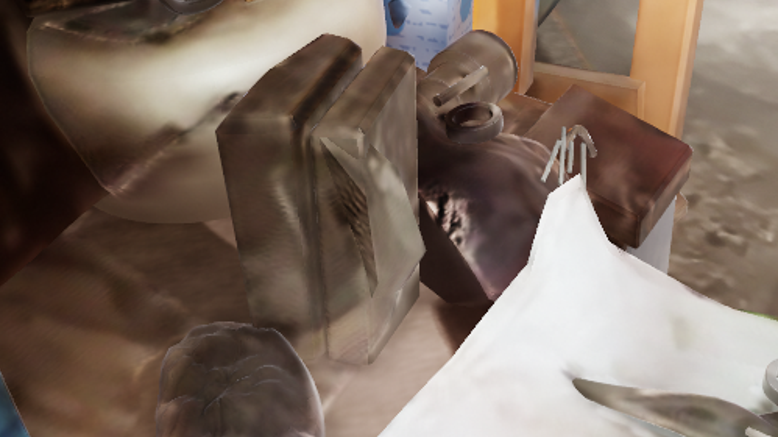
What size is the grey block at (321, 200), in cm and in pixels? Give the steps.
True size ≈ 20.3 cm
Endpoints: (311, 40), (331, 360)
Size in the image = √((331 - 311)² + (360 - 40)²) = 321 px
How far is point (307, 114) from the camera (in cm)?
51.6
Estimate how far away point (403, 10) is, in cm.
89.2
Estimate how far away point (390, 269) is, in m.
0.563
